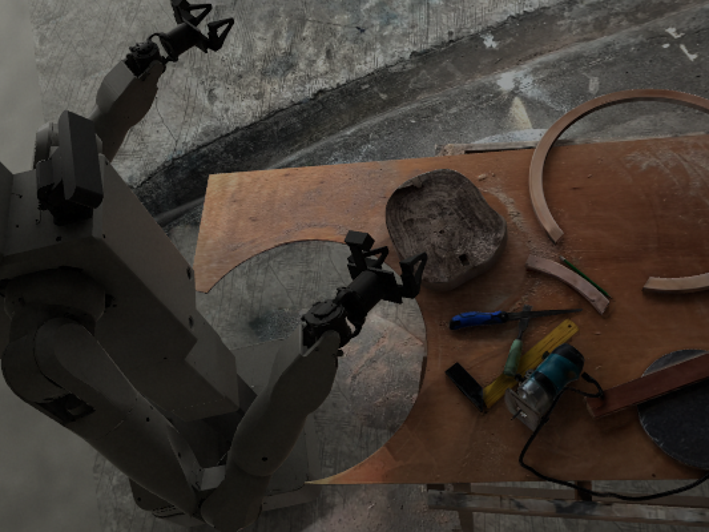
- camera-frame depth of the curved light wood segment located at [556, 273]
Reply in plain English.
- The estimated depth of the curved light wood segment located at [556, 273] from the camera is 157 cm.
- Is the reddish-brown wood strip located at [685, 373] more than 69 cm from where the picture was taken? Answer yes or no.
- yes
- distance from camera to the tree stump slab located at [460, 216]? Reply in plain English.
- The camera sees the tree stump slab located at [460, 216] at a depth of 165 cm.
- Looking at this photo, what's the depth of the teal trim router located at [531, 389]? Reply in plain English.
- The estimated depth of the teal trim router located at [531, 389] from the camera is 139 cm.
